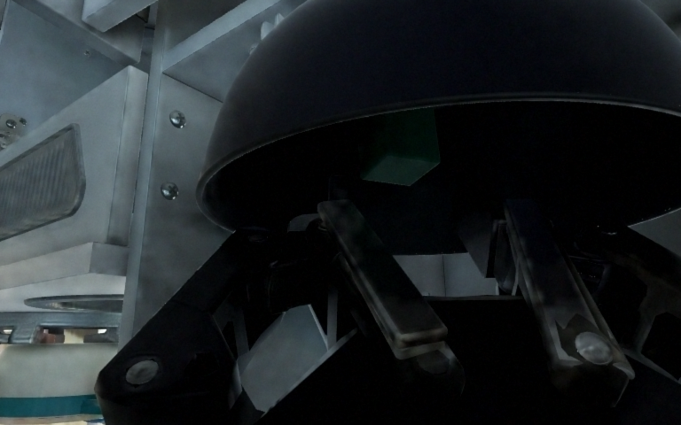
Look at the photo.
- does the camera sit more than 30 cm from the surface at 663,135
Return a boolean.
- False
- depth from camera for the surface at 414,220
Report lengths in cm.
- It's about 24.5 cm away.
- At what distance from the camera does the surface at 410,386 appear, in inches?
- 2.8 in.
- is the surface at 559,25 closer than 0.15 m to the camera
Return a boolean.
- True
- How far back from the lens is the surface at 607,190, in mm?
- The depth is 190 mm.
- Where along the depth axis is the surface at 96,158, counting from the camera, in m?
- About 0.191 m.
